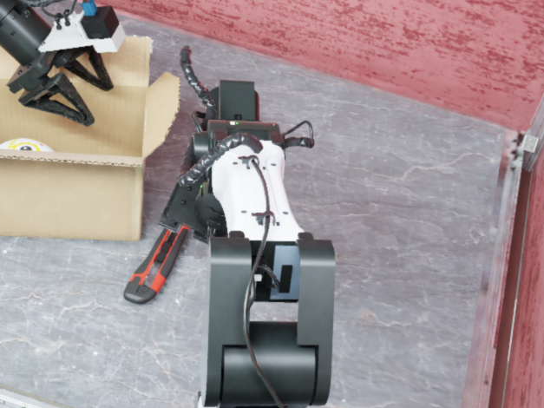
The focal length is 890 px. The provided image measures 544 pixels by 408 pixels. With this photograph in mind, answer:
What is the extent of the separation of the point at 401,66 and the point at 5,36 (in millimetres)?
689

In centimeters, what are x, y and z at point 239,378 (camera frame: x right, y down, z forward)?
(-2.3, 12.4, 63.7)

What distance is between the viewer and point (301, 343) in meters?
0.642

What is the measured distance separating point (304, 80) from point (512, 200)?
39.0 centimetres

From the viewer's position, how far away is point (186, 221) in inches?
38.63

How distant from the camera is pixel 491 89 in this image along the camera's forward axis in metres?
1.454

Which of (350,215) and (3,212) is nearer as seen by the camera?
(3,212)

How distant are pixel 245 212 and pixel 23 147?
553mm

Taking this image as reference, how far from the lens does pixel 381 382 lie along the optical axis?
1110 mm

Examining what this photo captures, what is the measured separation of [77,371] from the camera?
1065mm

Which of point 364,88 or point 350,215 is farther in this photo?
point 364,88

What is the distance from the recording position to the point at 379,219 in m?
1.293

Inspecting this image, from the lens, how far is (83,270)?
1.163m

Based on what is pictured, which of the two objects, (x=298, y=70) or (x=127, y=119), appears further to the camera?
(x=298, y=70)

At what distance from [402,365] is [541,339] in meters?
0.175

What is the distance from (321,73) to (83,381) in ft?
2.314

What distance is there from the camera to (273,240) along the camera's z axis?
2.155ft

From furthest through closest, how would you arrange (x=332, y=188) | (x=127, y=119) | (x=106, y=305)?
(x=332, y=188), (x=127, y=119), (x=106, y=305)

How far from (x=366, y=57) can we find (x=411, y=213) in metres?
0.312

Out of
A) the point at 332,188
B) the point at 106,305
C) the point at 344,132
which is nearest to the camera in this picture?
the point at 106,305

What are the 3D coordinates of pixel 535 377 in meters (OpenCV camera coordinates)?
(0.313, 0.206, 1.056)

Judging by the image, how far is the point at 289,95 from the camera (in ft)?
4.745

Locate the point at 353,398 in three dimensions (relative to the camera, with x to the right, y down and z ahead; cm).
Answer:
(10.0, 23.7, 109.0)
